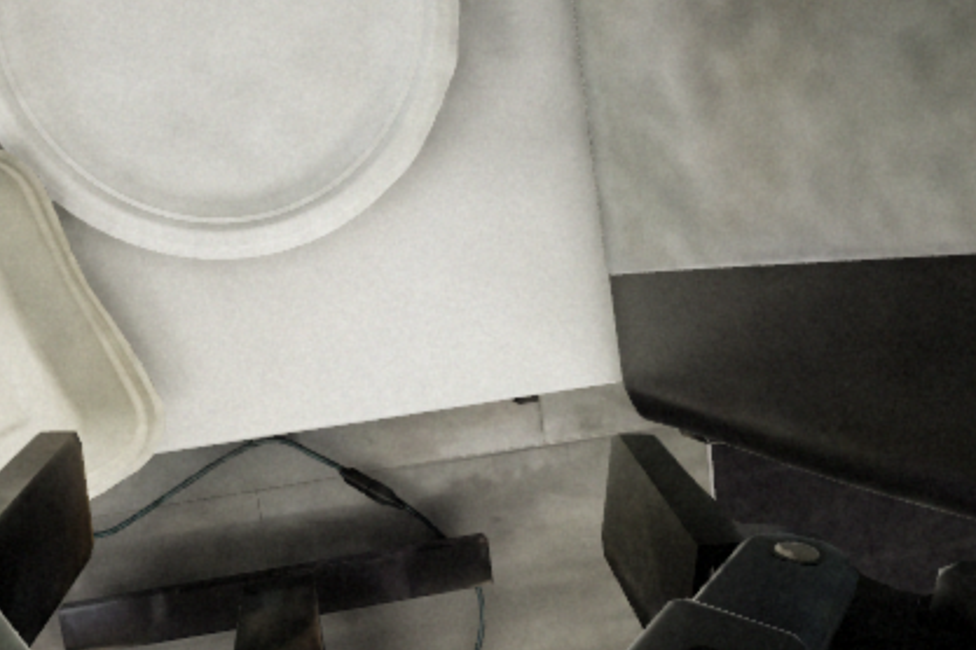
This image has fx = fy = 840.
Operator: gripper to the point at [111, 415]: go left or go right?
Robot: left
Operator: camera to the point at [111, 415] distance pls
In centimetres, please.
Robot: 35.2 cm
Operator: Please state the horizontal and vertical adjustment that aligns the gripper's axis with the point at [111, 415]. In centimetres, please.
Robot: 10.6 cm to the left, 6.5 cm down
